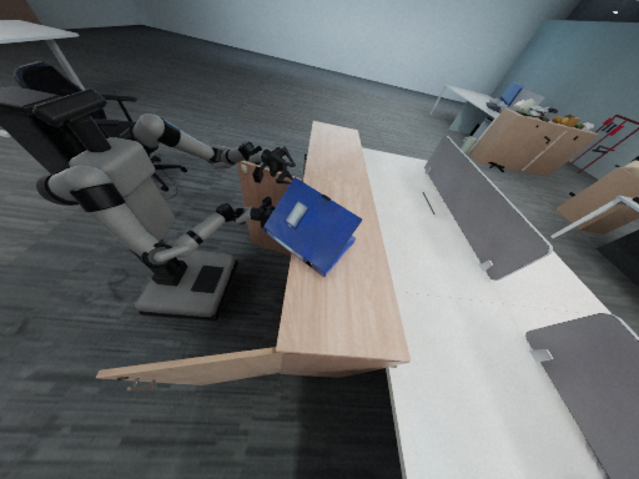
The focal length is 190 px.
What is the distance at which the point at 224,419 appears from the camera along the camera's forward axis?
1042mm

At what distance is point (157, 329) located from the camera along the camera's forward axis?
1247 millimetres

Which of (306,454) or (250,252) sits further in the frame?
(250,252)

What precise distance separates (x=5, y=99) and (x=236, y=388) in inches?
57.44

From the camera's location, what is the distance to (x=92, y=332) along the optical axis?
1181mm

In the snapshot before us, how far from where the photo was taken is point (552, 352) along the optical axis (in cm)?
74.4

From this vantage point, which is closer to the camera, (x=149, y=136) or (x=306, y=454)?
(x=149, y=136)

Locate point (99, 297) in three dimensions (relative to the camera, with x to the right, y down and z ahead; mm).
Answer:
(-1536, 405, 1305)

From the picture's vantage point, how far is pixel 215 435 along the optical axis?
1.000 m

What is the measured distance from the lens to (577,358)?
67.9cm

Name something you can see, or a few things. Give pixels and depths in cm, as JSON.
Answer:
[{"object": "cabinet door", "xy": [174, 366], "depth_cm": 49.2}, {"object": "blue folder", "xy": [330, 225], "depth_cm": 68.0}]

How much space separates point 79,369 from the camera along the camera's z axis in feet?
3.499

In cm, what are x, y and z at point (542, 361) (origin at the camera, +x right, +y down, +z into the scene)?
(91.1, 49.7, 76.5)

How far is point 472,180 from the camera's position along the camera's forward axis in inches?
47.89

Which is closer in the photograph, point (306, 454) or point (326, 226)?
point (326, 226)

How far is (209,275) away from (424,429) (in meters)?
1.386

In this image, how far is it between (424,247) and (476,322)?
42.4cm

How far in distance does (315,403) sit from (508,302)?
122.4cm
